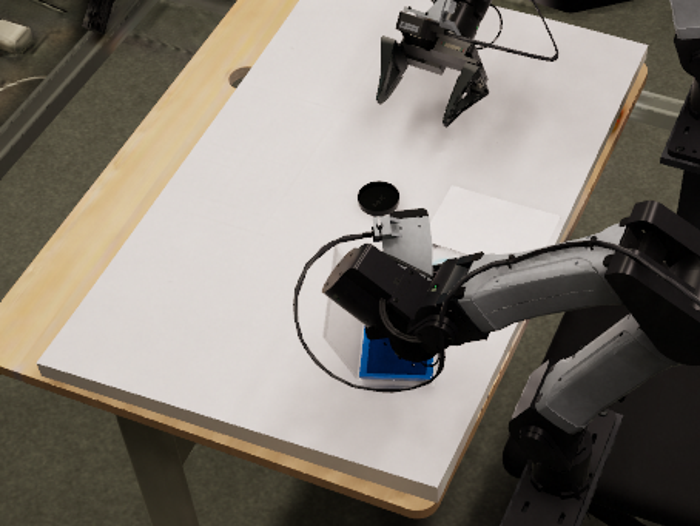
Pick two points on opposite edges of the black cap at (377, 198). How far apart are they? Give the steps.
Real size: about 5.3 cm
Edges: (357, 198), (399, 198)
Size in pixels = 399 - 357 = 42 px
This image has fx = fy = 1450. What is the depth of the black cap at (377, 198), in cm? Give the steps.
Distance = focal length * real size / size in pixels = 1450 * 5.3 / 42 = 183.0 cm
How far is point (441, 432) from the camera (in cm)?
161.5
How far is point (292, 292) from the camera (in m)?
1.742
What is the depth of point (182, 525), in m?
2.015
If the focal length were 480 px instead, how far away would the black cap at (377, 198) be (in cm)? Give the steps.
Distance = focal length * real size / size in pixels = 480 * 5.3 / 42 = 60.6 cm
